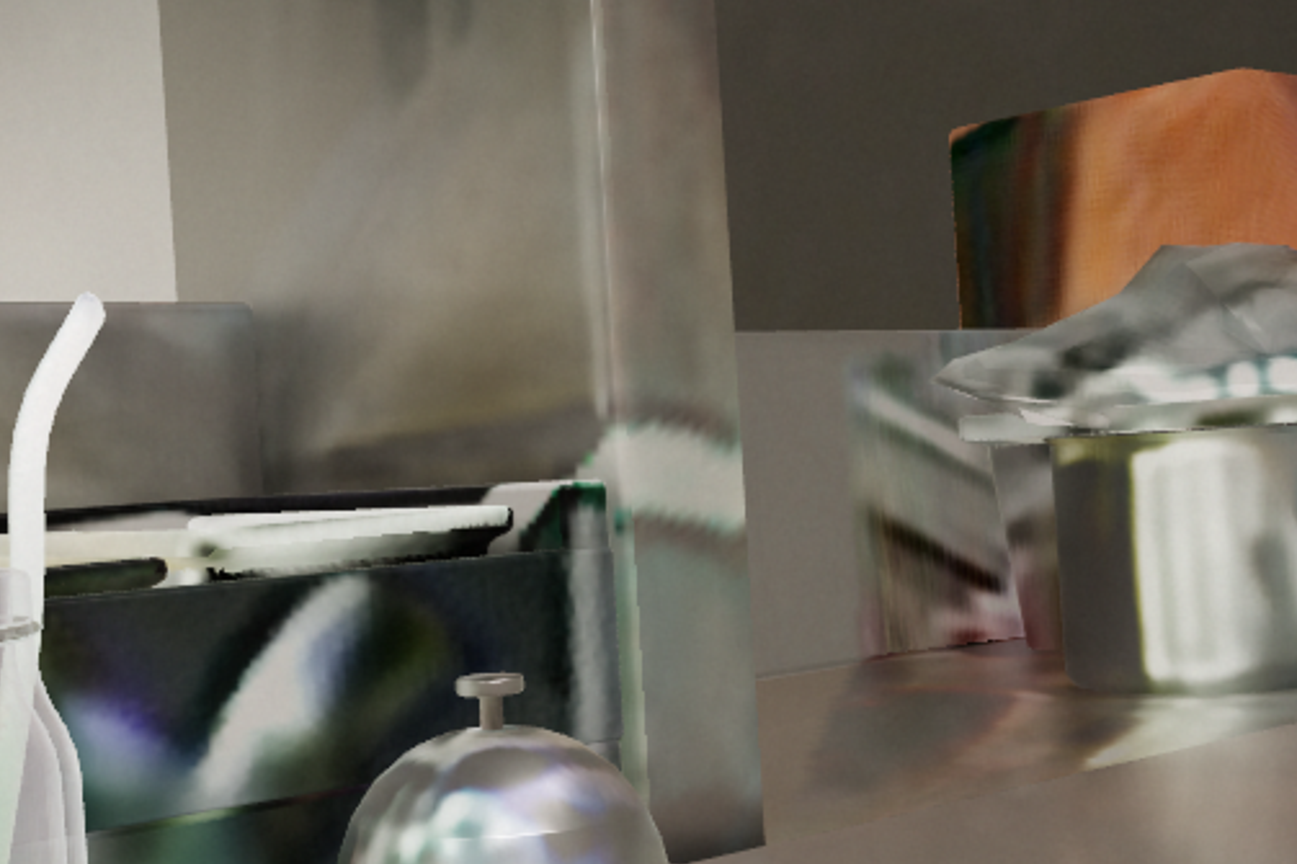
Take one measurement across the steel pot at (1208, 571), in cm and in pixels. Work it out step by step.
Real size ~ 11.1 cm
Edge pixels: (1188, 428), (1204, 693)
Size in pixels = sqrt((1204 - 1188)**2 + (693 - 428)**2) = 265 px
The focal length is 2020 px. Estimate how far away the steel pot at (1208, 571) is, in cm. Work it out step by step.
Distance = focal length * real size / size in pixels = 2020 * 11.1 / 265 = 84.6 cm
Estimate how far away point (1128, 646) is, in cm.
86.1
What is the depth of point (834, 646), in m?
1.024
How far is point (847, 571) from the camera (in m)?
1.032
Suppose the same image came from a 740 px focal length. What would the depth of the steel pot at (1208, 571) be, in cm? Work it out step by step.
Distance = focal length * real size / size in pixels = 740 * 11.1 / 265 = 31.0 cm
